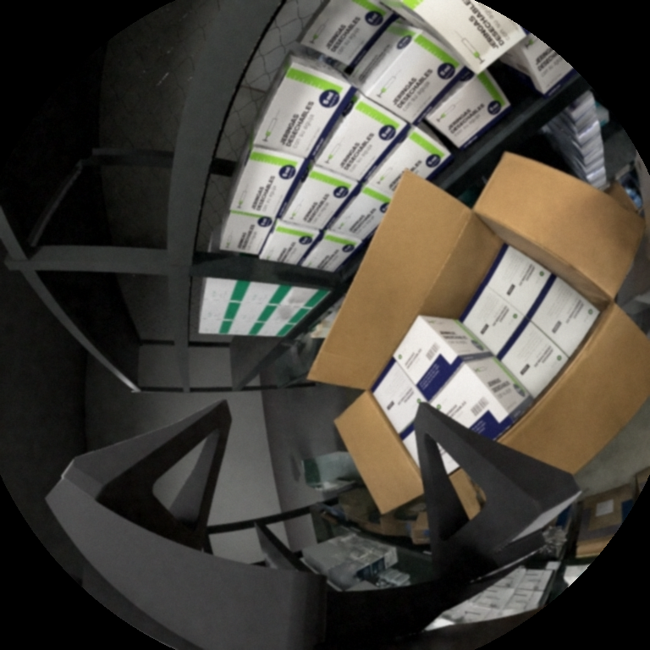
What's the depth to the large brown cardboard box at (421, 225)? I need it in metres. 0.492 metres.
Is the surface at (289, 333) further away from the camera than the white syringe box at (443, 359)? Yes.
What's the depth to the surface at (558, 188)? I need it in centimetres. 28.4 centimetres.
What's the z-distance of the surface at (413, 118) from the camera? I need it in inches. 14.9 inches.
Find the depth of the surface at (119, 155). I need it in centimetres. 62.2 centimetres.
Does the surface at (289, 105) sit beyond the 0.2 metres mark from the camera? Yes.
